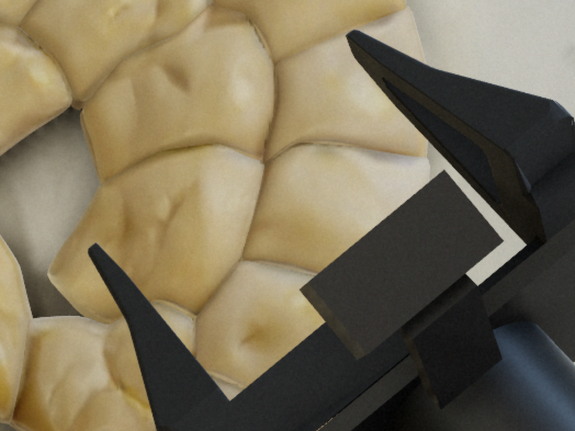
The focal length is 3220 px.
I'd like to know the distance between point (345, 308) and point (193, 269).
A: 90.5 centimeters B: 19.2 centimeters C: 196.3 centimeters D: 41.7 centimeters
B
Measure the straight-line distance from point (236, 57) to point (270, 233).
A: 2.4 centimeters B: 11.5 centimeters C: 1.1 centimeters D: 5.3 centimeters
D
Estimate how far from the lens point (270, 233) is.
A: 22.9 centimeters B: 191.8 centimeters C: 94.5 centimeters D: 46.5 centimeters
C
